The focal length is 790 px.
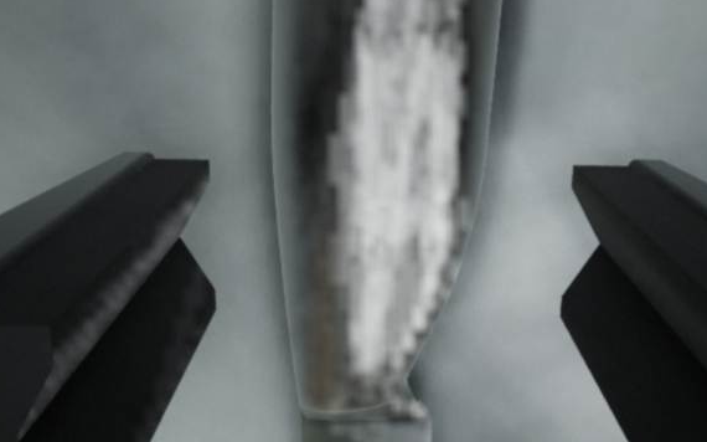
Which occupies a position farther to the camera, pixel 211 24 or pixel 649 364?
pixel 211 24

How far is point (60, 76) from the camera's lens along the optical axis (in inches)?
4.71

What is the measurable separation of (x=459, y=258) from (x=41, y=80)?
6.9cm

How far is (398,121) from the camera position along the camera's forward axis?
0.345 ft

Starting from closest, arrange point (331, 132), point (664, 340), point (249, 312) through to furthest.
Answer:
point (664, 340)
point (331, 132)
point (249, 312)

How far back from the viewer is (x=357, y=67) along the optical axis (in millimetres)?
100

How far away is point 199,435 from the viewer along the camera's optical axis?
0.519ft

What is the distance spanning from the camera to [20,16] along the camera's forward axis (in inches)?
4.52

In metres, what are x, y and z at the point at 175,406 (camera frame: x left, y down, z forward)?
(0.034, 0.036, 0.154)

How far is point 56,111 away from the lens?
0.122 m

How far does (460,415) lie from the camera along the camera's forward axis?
15.6 cm

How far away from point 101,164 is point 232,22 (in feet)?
0.102

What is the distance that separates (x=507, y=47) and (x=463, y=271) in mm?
40

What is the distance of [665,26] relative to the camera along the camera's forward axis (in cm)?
11.7

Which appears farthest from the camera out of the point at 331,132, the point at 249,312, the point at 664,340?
the point at 249,312

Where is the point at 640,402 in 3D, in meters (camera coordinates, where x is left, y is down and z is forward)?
(-0.029, 0.018, 0.079)

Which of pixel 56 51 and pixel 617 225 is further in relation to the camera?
pixel 56 51

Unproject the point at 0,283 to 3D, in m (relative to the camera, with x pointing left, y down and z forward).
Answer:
(0.027, 0.005, 0.062)

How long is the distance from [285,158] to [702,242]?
5.8 cm

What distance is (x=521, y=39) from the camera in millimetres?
117

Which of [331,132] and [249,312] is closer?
[331,132]
